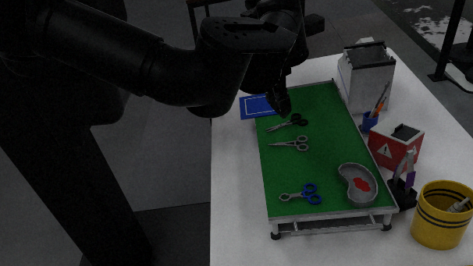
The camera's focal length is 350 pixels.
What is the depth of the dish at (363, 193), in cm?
75.0
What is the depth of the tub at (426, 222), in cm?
64.2
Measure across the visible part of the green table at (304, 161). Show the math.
Actual span ≈ 24.3 cm
Edges: (261, 167), (371, 153)
Span in pixels = √((371 − 261)² + (167 − 153)²) = 111 px
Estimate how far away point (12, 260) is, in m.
1.98
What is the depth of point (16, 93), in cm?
77.3
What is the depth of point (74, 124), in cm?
80.4
